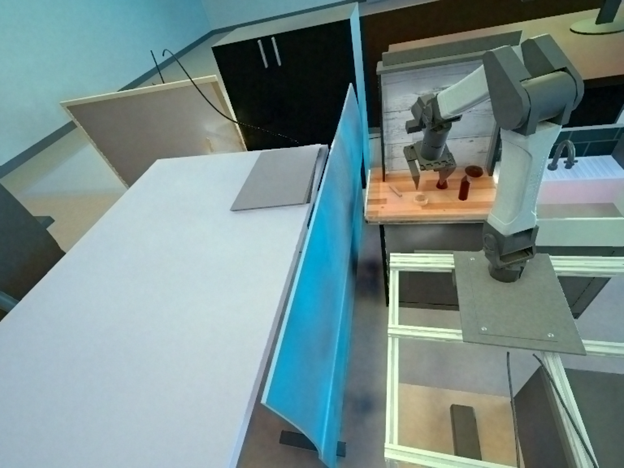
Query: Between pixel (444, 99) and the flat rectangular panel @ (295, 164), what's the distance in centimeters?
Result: Around 45.2 cm, point to point.
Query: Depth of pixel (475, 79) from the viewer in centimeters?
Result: 52.1 cm.
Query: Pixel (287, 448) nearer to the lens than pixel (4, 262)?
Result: No
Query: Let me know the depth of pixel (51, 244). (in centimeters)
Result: Depth: 97.7 cm.
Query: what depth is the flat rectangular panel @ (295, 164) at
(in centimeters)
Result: 92.8 cm.
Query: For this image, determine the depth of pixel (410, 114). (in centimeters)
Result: It's roughly 92.4 cm from the lens.
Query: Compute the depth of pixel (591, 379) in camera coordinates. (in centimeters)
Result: That's 62.8 cm.
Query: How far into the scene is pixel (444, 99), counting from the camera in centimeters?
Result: Somewhere near 62.1 cm.
